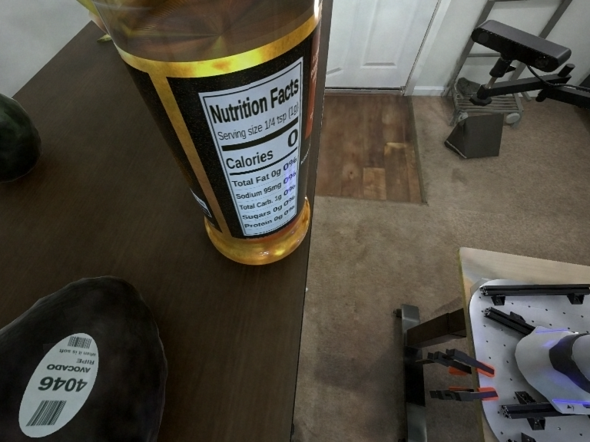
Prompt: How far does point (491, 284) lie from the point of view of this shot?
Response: 35.0 inches

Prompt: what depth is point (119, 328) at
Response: 3.2 inches

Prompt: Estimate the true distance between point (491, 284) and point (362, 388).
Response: 31.6 inches

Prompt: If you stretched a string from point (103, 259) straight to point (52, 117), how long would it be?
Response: 6.5 inches

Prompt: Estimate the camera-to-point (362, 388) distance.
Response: 52.6 inches

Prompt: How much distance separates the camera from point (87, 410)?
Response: 2.4 inches

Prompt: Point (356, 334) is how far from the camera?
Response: 57.6 inches

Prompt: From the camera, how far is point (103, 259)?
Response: 5.5 inches

